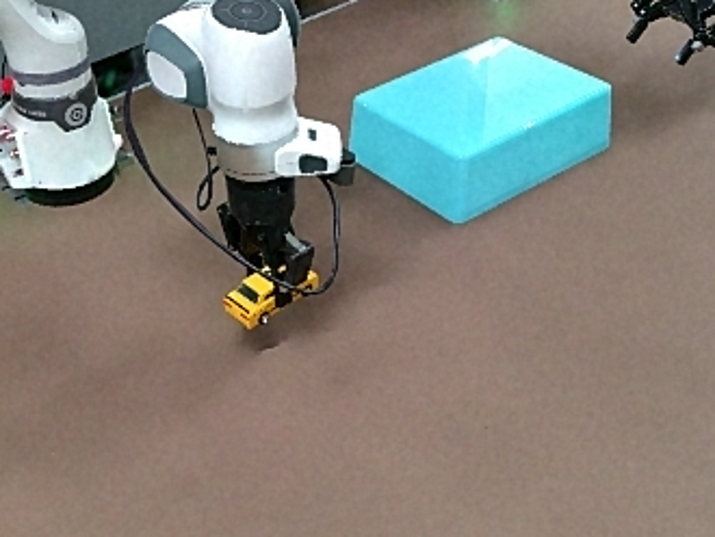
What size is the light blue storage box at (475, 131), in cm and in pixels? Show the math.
Actual size ≈ 34.8 cm
Edge pixels: (376, 173), (598, 80)
Size in pixels = sqrt((598 - 376)^2 + (173 - 80)^2) = 241 px
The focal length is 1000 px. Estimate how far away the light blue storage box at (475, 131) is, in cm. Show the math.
Depth = focal length * actual size / size in pixels = 1000 * 34.8 / 241 = 144.4 cm
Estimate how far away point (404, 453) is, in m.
1.03
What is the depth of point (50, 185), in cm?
143.4
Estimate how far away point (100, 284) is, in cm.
130.3
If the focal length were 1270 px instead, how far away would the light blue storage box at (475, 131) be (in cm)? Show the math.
Depth = focal length * actual size / size in pixels = 1270 * 34.8 / 241 = 183.4 cm
